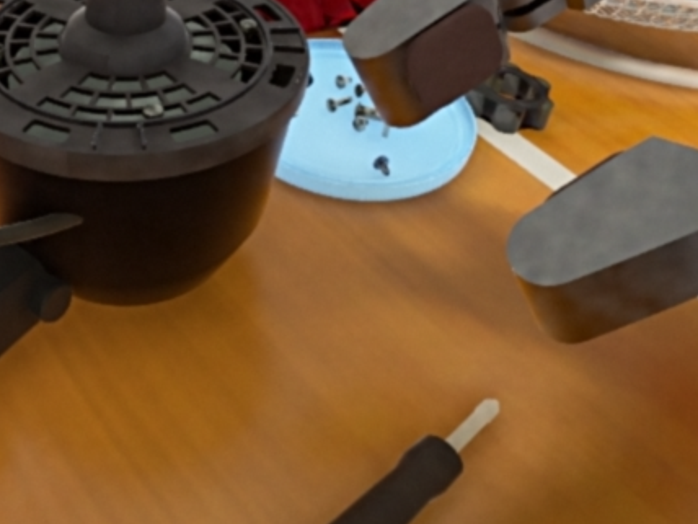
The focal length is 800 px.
The distance between the lens and point (651, 240) is one hundred sixty-one millimetres.
Of the black fan motor assembly located at (61, 126) and point (576, 227), the camera is farther from the black fan motor assembly located at (61, 126).
Point (13, 139) sits two hundred nine millimetres from the camera.
The camera sees point (196, 165) at a depth of two hundred twenty-three millimetres.
